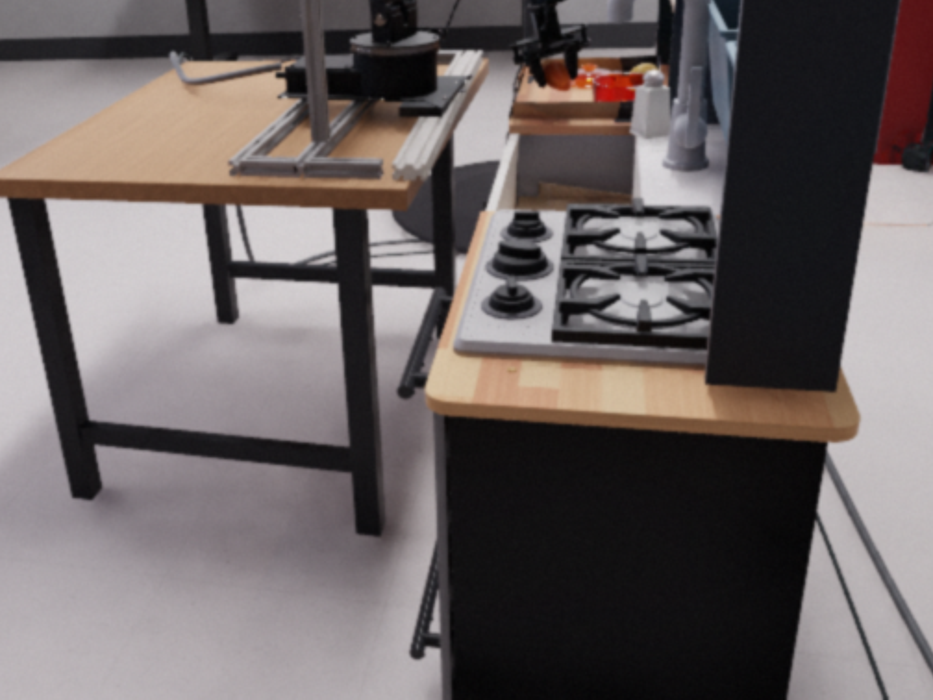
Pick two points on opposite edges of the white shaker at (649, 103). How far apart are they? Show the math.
Real span ≈ 8.1 cm
Opposite edges: (649, 70), (649, 138)
Apparent span = 138 - 70 = 68 px
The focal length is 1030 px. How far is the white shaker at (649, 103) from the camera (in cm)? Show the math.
Distance = focal length · real span / apparent span = 1030 · 8.1 / 68 = 122.7 cm
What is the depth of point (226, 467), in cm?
161.6
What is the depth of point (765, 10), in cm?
61.2
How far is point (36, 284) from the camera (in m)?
1.414
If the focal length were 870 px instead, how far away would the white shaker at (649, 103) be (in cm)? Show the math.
Distance = focal length · real span / apparent span = 870 · 8.1 / 68 = 103.6 cm
